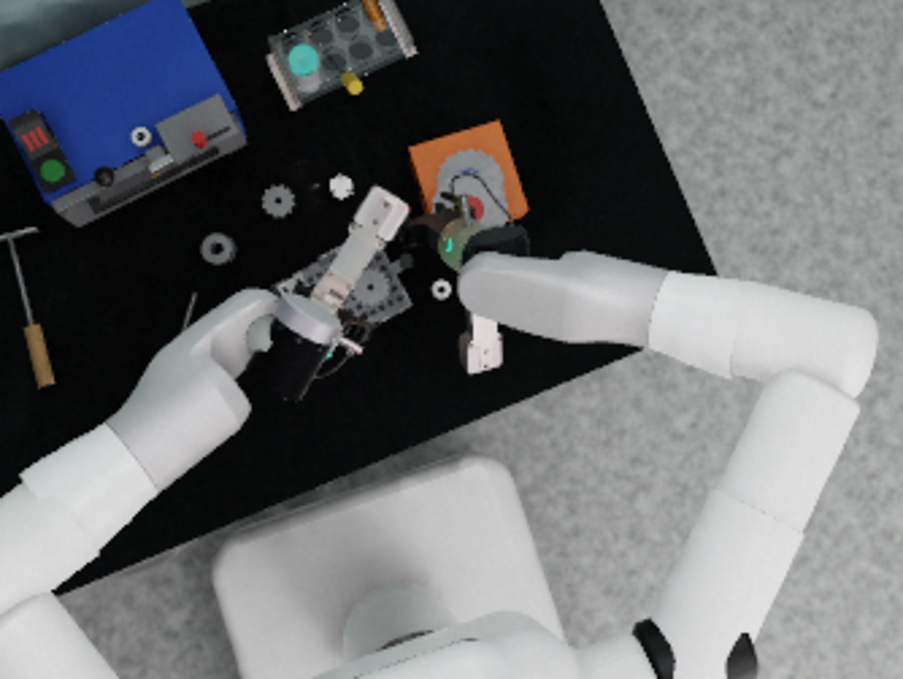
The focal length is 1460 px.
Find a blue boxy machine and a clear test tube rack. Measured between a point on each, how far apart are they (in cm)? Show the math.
Blue boxy machine: at (147, 71), depth ≈ 160.7 cm
Clear test tube rack: at (358, 33), depth ≈ 172.8 cm
Offset across the image ≈ 22.9 cm
Depth offset = 172.8 - 160.7 = 12.1 cm
Total distance = √(offset across the image² + depth offset²) = √(22.9² + 12.1²) = 25.9 cm
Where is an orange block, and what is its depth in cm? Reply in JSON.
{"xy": [444, 147], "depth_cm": 173.7}
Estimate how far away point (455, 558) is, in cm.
221.1
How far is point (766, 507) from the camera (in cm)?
126.7
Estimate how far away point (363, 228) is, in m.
1.380
